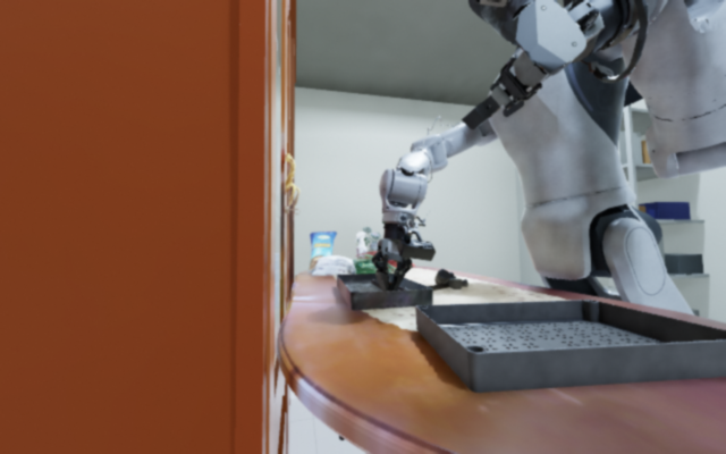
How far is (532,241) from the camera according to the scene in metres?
0.715

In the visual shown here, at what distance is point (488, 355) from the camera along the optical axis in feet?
0.720

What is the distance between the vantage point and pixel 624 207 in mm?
694

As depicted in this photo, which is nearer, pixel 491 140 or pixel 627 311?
pixel 627 311

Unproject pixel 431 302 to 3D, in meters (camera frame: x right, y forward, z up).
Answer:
(0.136, 0.518, -0.149)

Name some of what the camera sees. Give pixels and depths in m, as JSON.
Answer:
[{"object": "black tray", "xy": [675, 353], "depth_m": 0.235}, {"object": "white packet", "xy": [327, 265], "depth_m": 1.004}]

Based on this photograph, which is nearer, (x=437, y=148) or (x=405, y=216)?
(x=405, y=216)

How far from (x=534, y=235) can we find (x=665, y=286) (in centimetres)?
28.1

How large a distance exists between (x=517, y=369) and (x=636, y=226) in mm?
629

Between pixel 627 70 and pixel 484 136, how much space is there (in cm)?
70.8

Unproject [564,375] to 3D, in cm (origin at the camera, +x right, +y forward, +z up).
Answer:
(17.3, 22.5, -12.7)

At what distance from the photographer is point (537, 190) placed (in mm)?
692

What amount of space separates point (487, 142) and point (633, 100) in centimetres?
37.1

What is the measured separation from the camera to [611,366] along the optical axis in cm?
22.9

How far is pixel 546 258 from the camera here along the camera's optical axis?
68.5cm

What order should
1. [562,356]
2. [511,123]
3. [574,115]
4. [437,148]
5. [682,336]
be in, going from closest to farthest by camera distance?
1. [562,356]
2. [682,336]
3. [574,115]
4. [511,123]
5. [437,148]

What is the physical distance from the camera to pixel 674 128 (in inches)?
15.24

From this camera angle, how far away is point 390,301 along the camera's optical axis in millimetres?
501
